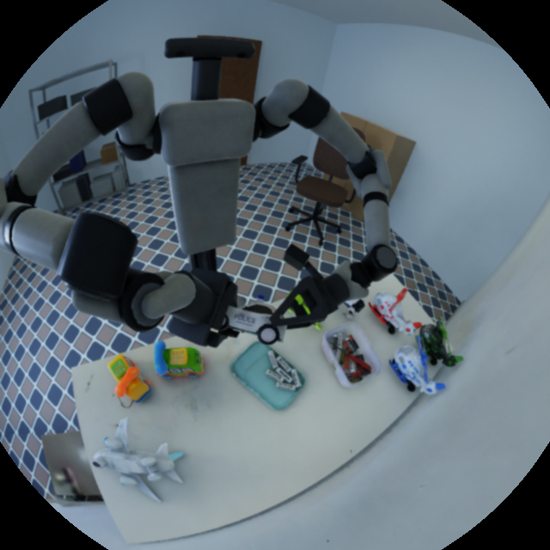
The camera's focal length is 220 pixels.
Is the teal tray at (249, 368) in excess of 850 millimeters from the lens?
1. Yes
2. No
2
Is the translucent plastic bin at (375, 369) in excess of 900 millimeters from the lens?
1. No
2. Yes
1
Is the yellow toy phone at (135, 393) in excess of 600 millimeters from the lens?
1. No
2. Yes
1
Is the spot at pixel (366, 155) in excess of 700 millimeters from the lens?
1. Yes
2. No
2
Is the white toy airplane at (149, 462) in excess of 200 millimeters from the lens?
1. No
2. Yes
2
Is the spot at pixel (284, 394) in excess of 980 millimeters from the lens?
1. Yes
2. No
2
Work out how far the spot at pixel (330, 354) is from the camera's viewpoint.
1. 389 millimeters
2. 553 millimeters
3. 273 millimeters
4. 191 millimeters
2
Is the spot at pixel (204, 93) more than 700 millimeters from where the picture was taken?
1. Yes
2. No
2
